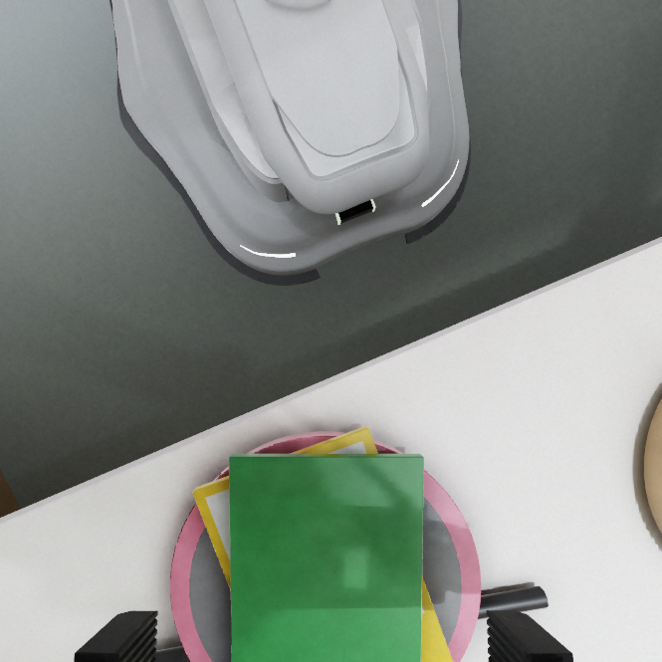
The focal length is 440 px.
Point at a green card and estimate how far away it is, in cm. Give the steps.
Location: (301, 576)
Opposite edges: (230, 587), (421, 587)
Apparent span = 421 - 230 = 191 px
Physical span ~ 5.4 cm
Distance from the camera = focal length * physical span / apparent span = 440 * 5.4 / 191 = 12.4 cm
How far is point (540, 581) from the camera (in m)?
0.141
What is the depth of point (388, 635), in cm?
12.4
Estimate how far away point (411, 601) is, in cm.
12.4
